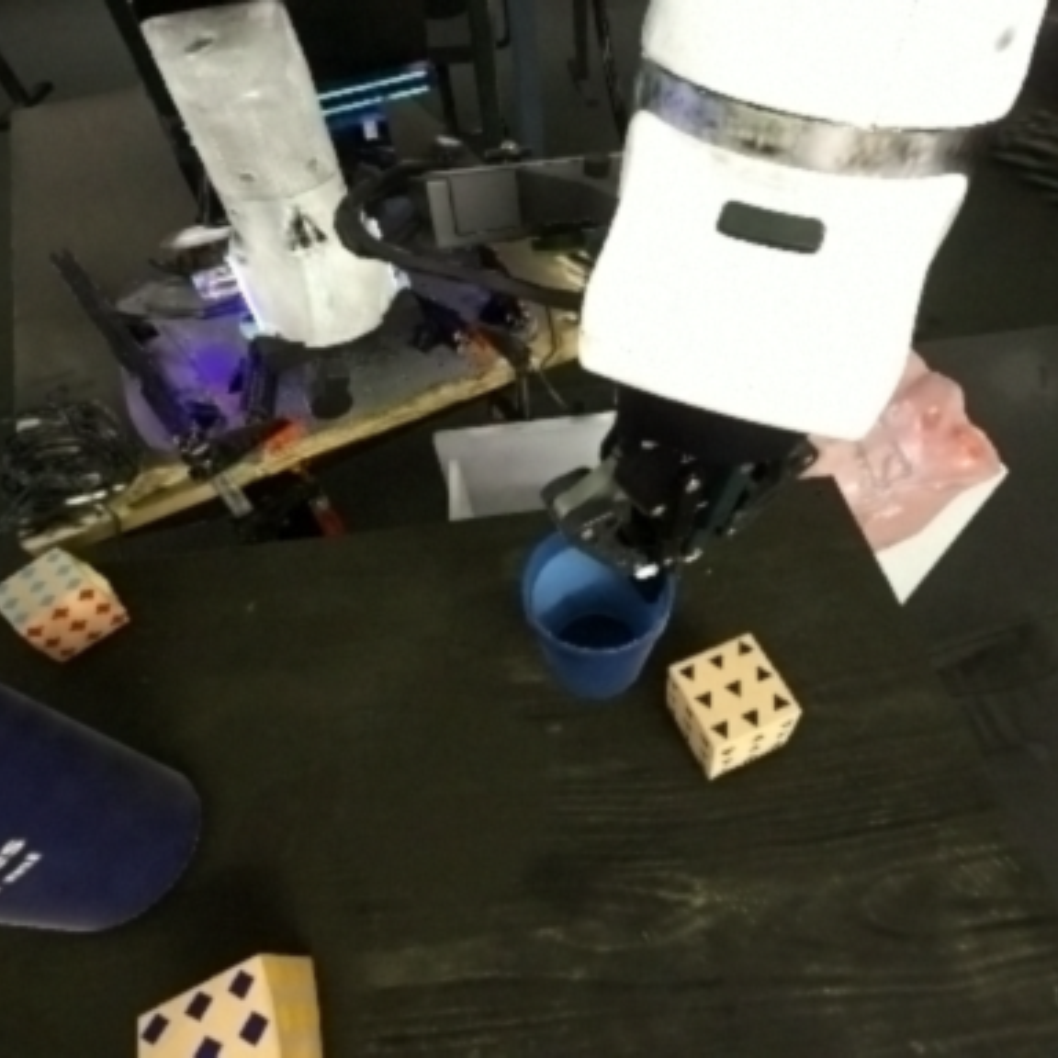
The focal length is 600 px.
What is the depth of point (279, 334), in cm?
62.1
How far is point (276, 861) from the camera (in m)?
0.362
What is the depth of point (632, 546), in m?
0.267
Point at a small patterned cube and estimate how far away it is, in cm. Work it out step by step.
Pixel: (28, 602)
Edge pixels: (30, 563), (86, 647)
Size in the image = √((86 - 30)² + (647 - 563)²) = 101 px
True size ≈ 7.1 cm
Distance from the camera = focal length · true size / size in the image = 600 · 7.1 / 101 = 42.2 cm
